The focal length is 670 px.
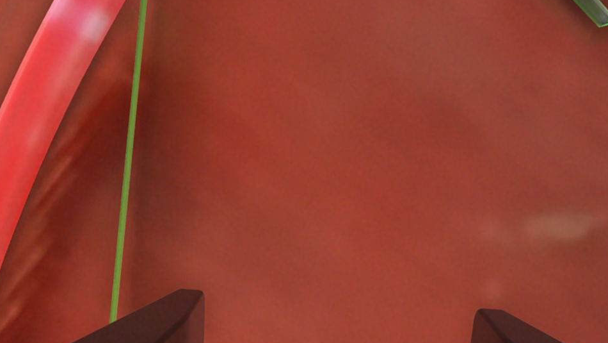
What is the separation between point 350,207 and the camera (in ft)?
0.474

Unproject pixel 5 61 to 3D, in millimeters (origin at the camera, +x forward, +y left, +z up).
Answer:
(143, 64, 23)

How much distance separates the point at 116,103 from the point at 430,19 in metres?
0.070

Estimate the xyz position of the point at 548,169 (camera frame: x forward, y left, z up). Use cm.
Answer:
(14.4, -5.3, 0.0)

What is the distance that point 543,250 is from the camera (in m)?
0.145

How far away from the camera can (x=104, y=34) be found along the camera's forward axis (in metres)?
0.129

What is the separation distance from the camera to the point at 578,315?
0.145 meters

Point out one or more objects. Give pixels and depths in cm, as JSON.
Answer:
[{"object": "green leaf", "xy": [137, 62], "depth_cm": 13.7}, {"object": "red tie strip", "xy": [87, 28], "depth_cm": 12.9}]

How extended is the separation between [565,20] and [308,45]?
0.055m

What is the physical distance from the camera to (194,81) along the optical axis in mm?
143

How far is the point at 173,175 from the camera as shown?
144mm

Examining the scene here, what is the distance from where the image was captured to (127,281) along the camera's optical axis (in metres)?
0.144

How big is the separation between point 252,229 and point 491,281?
53 millimetres

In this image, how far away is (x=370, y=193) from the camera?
14.4 cm

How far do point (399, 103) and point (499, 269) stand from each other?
0.138 ft
